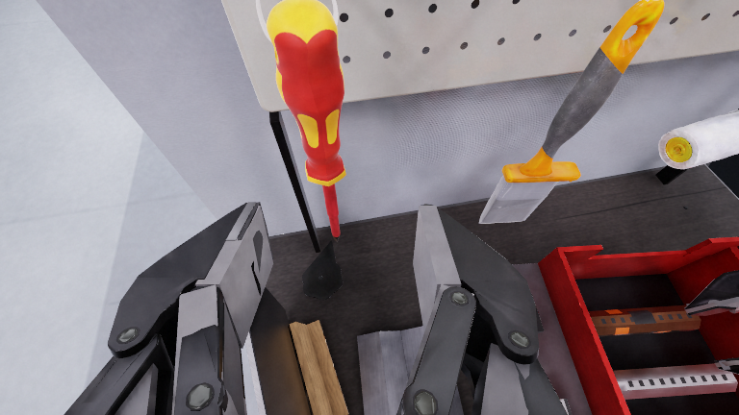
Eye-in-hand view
viewer distance to the red screwdriver seen at column 307, row 88 (centimetres): 13
the white bar seen at column 646, row 388 → the spot at column 225, row 117 length (centimetres): 46
farther of the spot at column 390, row 21 and the paint roller seen at column 682, row 141: paint roller seen at column 682, row 141
range to the orange putty knife seen at column 518, row 206 (centimetres): 31
